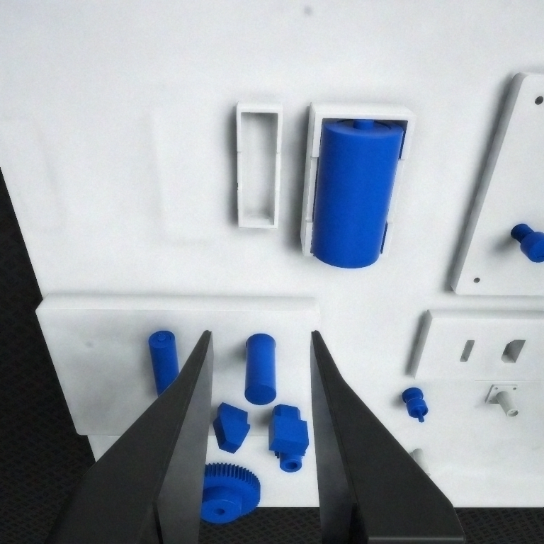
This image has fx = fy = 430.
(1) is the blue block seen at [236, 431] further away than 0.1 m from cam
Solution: Yep.
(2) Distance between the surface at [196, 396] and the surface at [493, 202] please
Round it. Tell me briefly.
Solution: About 0.16 m.
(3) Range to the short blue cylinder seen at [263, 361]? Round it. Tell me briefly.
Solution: The depth is 0.22 m.
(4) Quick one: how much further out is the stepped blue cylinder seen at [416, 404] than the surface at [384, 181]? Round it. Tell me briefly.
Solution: I'd say 0.10 m.
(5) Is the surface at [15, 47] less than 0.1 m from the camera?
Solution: Nope.
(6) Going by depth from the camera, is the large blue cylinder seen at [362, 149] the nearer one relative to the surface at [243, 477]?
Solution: Yep.
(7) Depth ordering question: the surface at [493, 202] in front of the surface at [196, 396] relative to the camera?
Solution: Nope.
